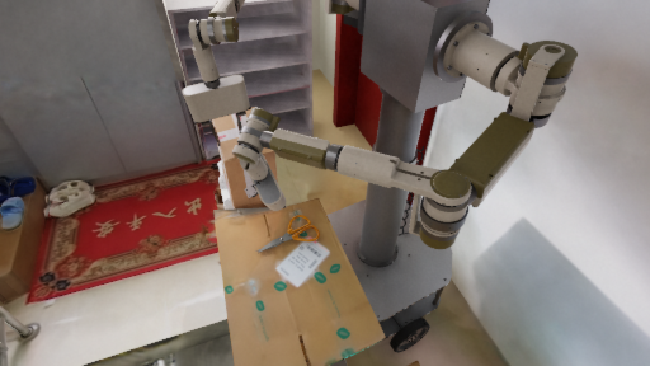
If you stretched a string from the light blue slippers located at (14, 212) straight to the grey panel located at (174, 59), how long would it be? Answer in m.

1.22 metres

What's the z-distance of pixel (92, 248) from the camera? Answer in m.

2.10 metres

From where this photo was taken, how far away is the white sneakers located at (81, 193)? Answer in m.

2.29 metres

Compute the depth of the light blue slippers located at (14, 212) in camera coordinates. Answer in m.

2.04 metres

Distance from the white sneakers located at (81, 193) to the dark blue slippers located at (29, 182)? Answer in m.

0.27 metres

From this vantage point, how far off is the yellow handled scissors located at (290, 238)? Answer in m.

1.04 metres

